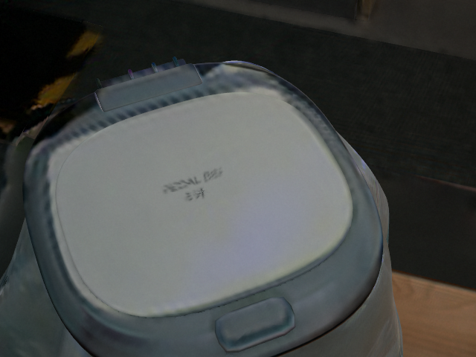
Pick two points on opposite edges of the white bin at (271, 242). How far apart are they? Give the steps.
Actual size ≈ 20.1 cm
Edges: (23, 206), (376, 206)
Size in pixels = 376 - 23 = 353 px
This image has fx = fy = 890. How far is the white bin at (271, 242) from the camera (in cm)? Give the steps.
Distance = focal length * actual size / size in pixels = 890 * 20.1 / 353 = 50.7 cm
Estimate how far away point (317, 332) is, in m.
0.462
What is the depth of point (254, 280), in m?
0.471
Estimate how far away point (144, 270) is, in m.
0.475
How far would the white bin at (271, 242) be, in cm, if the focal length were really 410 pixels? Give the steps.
Distance = focal length * actual size / size in pixels = 410 * 20.1 / 353 = 23.3 cm
